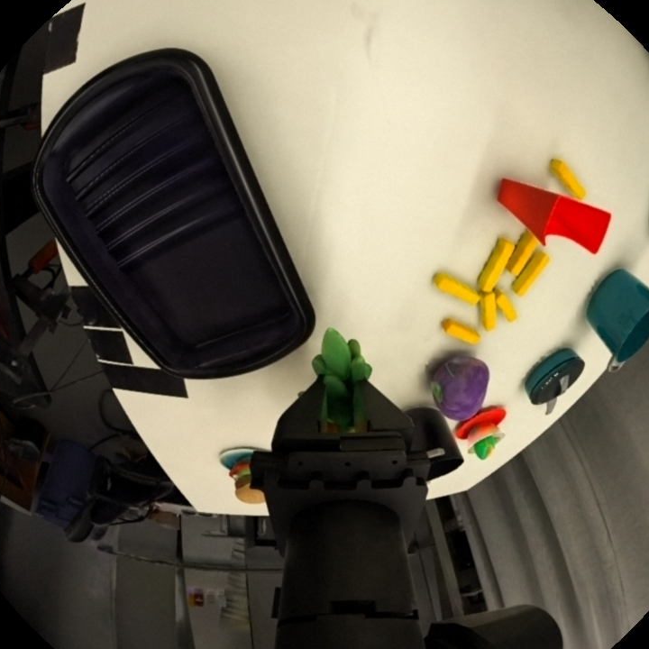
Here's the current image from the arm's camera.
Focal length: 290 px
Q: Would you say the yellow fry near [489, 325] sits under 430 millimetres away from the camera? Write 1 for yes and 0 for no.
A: 1
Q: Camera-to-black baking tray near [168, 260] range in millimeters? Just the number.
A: 197
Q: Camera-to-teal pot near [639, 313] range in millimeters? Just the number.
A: 196
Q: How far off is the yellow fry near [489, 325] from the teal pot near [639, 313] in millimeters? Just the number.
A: 213
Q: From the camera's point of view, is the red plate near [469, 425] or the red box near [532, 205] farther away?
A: red plate
